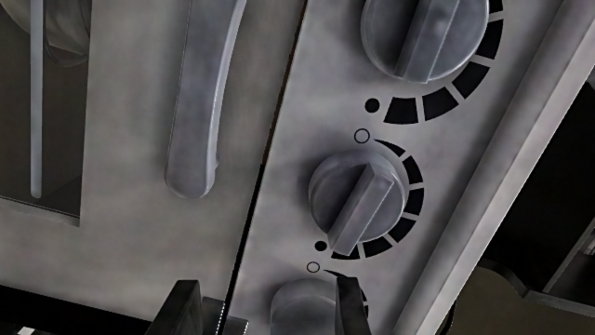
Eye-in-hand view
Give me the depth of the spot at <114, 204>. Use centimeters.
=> about 16.2 centimeters
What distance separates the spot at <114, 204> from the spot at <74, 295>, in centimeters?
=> about 6.6 centimeters
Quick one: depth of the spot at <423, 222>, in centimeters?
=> about 15.5 centimeters
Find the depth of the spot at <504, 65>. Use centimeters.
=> about 12.8 centimeters
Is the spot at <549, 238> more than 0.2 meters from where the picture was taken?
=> yep
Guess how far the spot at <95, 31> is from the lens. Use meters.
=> about 0.134 meters
